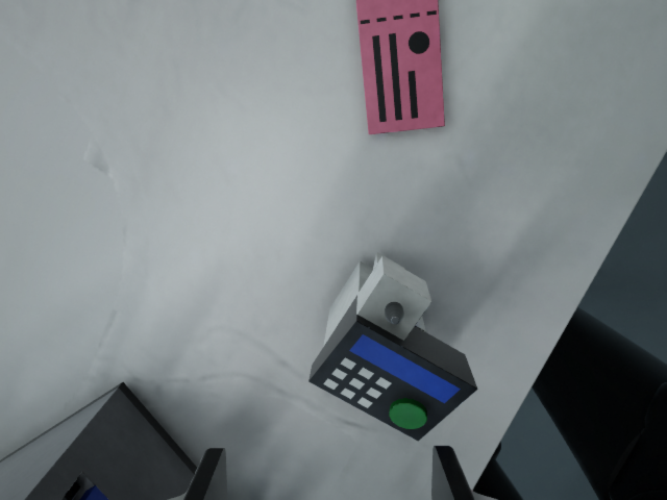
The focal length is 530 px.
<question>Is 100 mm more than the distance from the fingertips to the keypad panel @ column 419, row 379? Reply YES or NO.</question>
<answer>YES</answer>
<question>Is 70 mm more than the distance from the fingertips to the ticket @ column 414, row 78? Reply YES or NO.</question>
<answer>NO</answer>
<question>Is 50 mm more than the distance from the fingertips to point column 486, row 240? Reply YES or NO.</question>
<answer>NO</answer>
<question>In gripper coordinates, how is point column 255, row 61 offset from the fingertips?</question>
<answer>left 33 mm, up 148 mm, forward 72 mm</answer>
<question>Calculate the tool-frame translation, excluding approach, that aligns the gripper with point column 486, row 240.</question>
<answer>right 74 mm, up 67 mm</answer>
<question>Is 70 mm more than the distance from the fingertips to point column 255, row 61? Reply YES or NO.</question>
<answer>NO</answer>
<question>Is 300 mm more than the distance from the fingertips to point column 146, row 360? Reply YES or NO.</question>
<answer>YES</answer>
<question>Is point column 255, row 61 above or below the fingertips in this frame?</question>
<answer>above</answer>
